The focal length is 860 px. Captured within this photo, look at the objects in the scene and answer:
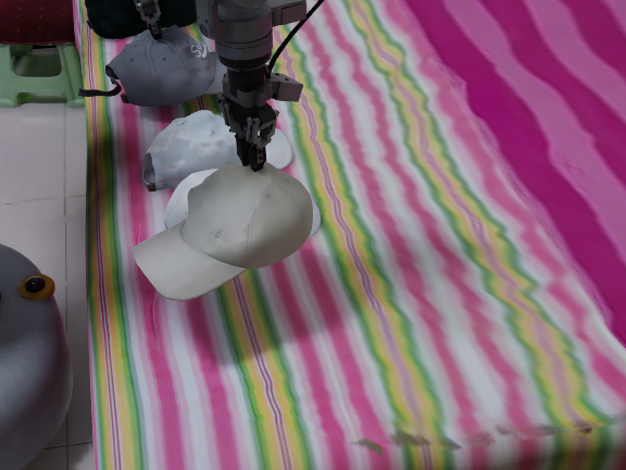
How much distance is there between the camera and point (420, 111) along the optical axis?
177.9cm

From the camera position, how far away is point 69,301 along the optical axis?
2.026 m

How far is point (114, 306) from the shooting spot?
138.1cm

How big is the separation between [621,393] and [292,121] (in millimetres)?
813

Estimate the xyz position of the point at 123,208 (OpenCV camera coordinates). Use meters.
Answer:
(-0.343, -0.048, 1.542)

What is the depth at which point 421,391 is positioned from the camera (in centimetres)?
124.1

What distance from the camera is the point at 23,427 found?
1.539 metres

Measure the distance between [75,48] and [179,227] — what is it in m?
1.477

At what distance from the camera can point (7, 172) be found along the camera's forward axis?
2378 millimetres

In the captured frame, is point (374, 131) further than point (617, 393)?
Yes

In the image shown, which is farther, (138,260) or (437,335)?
(437,335)

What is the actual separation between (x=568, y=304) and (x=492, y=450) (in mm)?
319

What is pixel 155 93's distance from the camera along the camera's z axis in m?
1.667

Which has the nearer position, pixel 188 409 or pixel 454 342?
pixel 188 409

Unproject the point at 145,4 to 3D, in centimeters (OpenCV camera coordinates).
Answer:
(-30.9, -42.3, 157.0)

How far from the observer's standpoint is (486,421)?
1.212 meters

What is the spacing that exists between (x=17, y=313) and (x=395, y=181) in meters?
0.758
